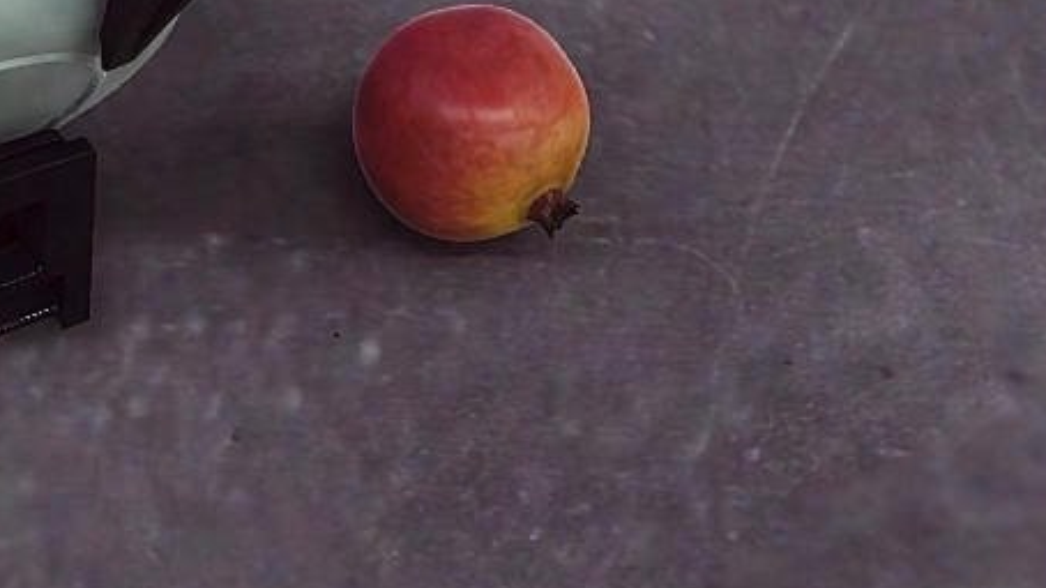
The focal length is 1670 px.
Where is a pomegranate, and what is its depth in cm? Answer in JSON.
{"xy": [461, 137], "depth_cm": 52.8}
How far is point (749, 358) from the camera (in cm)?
57.3
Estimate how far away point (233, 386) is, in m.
0.533
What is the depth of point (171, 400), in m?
0.526
